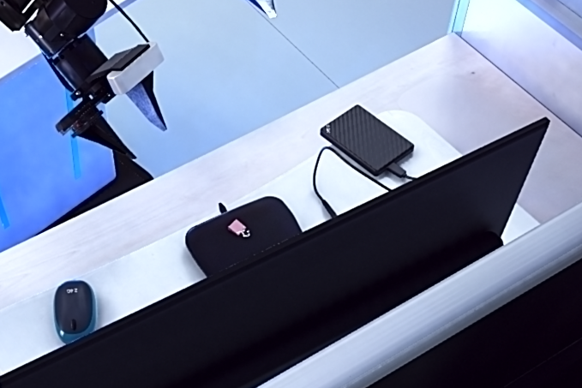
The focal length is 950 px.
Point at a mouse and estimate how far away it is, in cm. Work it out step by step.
Pixel: (70, 318)
Endpoints: (53, 312), (96, 312)
Span in pixels = 96 - 53 = 43 px
Real span ≈ 5.5 cm
Depth = focal length × real span / span in pixels = 950 × 5.5 / 43 = 121.5 cm
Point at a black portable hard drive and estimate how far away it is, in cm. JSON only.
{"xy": [377, 138], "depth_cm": 138.6}
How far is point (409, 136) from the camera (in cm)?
140.5
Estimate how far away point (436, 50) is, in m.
1.590
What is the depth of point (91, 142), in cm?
208.8
